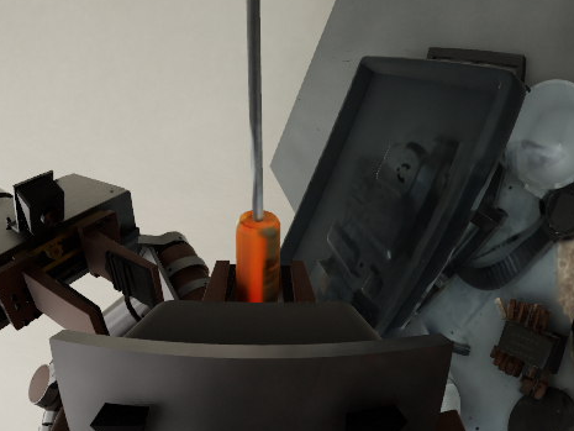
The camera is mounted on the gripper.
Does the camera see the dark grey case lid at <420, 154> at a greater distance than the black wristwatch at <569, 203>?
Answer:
Yes.
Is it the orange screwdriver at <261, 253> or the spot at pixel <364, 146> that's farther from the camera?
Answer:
The spot at pixel <364, 146>.
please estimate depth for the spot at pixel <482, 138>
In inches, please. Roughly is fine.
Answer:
10 in.
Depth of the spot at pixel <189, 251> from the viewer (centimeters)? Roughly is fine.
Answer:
47 cm.
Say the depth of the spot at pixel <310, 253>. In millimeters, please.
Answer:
574 mm.
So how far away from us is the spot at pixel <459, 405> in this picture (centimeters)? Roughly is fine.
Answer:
29 cm.
